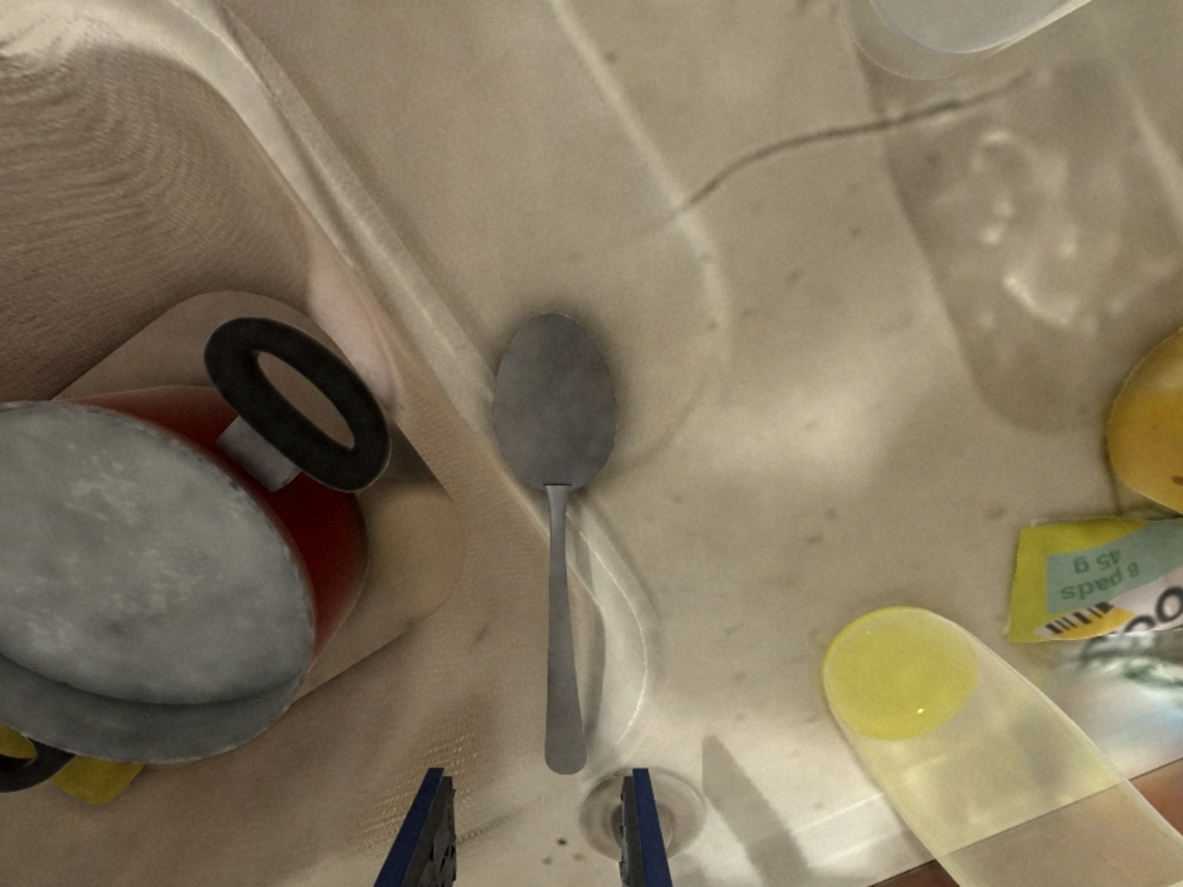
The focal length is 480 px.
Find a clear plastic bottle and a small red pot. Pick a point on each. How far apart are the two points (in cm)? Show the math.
Clear plastic bottle: pixel (1044, 817), depth ≈ 11.5 cm
Small red pot: pixel (159, 639), depth ≈ 25.0 cm
Offset across the image ≈ 33.4 cm
Depth offset = 25.0 - 11.5 = 13.5 cm
Distance = √(offset across the image² + depth offset²) = √(33.4² + 13.5²) = 36.0 cm
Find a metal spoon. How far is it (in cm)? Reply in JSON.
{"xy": [564, 396], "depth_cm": 16.0}
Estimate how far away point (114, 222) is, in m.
0.204
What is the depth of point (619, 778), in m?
0.206
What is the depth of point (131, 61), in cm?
15.0
